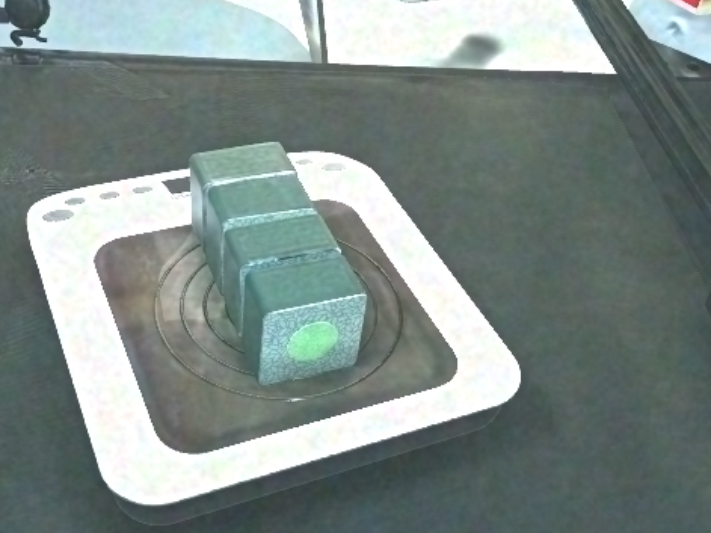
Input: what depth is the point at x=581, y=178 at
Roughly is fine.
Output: Approximately 20 in.
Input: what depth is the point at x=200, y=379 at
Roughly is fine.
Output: Approximately 13 in.
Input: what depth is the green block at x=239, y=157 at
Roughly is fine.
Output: Approximately 15 in.
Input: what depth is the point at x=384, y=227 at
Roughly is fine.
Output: Approximately 16 in.
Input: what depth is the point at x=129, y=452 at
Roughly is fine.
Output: Approximately 12 in.
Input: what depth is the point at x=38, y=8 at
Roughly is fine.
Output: Approximately 21 in.
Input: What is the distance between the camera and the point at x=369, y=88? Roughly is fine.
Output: Approximately 22 in.
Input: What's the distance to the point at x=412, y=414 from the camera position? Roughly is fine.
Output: Approximately 13 in.
